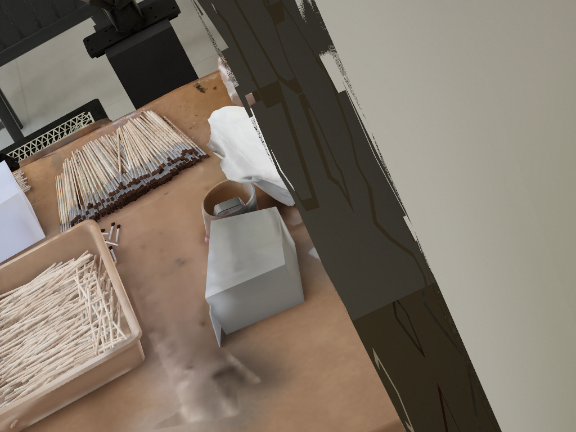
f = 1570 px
Operator: Let me check the distance from the white box at pixel x=250, y=284 to the surface at x=29, y=342. In centimeters, please.
Robot: About 39 cm apart.
Operator: Distance between the surface at x=76, y=228 and the surface at x=173, y=73 please
In centimeters, please.
Robot: It's about 63 cm.
Operator: What's the depth to the surface at x=29, y=342 in centimeters?
Robot: Maybe 246 cm.
